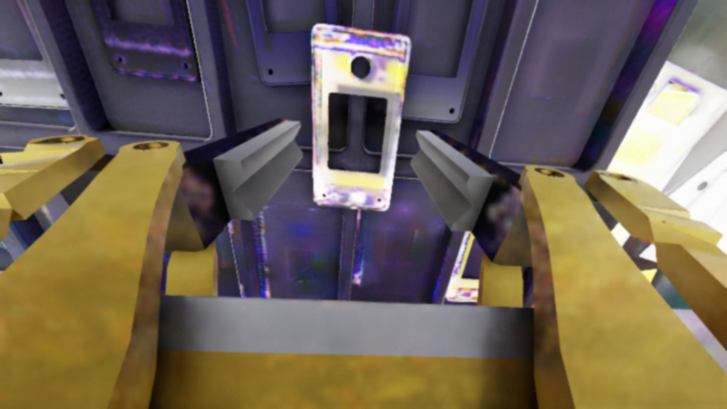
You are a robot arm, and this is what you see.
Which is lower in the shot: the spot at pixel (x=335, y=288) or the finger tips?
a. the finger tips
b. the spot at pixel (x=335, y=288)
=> b.
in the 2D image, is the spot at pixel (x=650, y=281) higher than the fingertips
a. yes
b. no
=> b.
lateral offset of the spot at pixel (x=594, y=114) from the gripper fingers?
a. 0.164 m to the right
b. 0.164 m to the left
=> a.
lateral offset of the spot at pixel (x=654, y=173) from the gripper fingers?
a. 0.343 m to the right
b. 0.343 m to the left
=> a.
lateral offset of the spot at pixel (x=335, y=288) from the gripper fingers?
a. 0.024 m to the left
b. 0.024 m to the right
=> a.
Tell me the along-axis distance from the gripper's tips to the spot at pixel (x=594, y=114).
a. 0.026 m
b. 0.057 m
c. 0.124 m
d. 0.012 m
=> a.
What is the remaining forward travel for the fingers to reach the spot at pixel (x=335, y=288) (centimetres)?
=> 0.6 cm.
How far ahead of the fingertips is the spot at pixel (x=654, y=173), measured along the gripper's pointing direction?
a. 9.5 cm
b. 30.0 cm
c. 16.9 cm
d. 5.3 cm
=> a.
